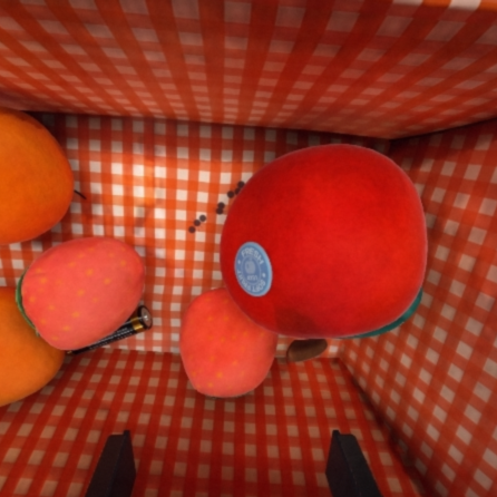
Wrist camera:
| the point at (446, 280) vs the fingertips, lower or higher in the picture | higher |
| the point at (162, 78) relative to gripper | left 2.2 cm, up 11.9 cm, forward 2.5 cm |
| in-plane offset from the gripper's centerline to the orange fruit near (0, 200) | left 8.3 cm, up 8.1 cm |
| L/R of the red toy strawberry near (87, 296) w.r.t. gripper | left |
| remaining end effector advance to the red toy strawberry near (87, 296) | 3.1 cm |
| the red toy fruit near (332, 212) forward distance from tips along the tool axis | 0.9 cm |
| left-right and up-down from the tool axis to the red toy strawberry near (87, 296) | left 5.8 cm, up 4.1 cm |
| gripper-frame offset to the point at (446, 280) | right 8.6 cm, up 4.9 cm, forward 2.9 cm |
